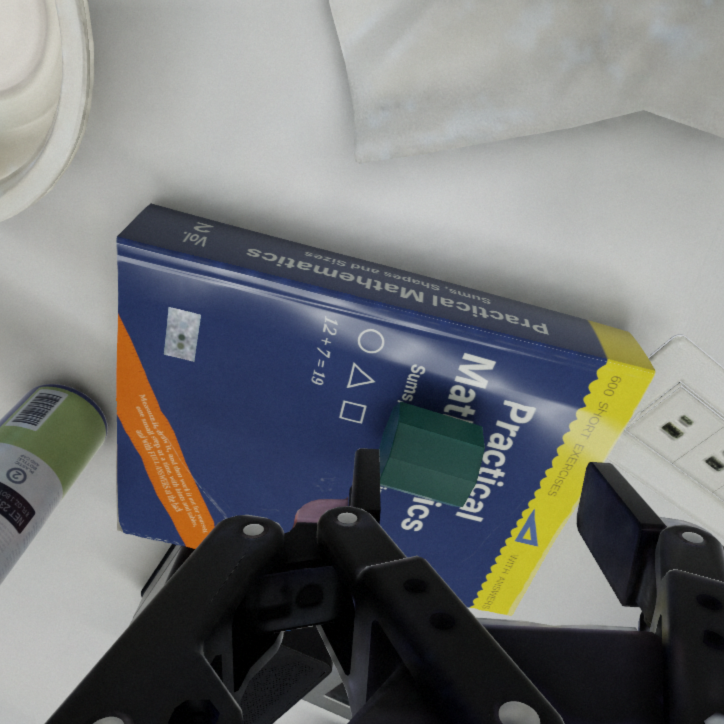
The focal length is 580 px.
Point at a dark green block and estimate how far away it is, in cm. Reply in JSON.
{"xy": [424, 441], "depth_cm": 25.0}
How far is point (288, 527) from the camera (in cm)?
32.9
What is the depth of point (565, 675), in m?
0.09
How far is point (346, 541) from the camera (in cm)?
11.2
